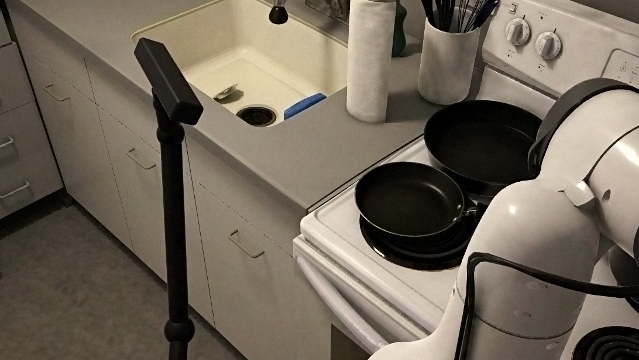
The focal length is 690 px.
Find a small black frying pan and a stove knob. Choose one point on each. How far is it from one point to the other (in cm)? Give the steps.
Small black frying pan: at (395, 209), depth ≈ 131.0 cm
Stove knob: at (545, 43), depth ≈ 134.8 cm
Gap across the image ≈ 43.7 cm
Depth gap = 134.8 - 131.0 = 3.8 cm
Straight-line distance = √(gap across the image² + depth gap²) = √(43.7² + 3.8²) = 43.9 cm
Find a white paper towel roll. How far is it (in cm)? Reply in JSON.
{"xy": [370, 98], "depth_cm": 148.4}
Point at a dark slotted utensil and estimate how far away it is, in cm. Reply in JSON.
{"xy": [444, 20], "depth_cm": 144.2}
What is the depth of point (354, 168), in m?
1.41
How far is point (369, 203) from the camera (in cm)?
132.0
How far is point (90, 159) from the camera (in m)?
2.18
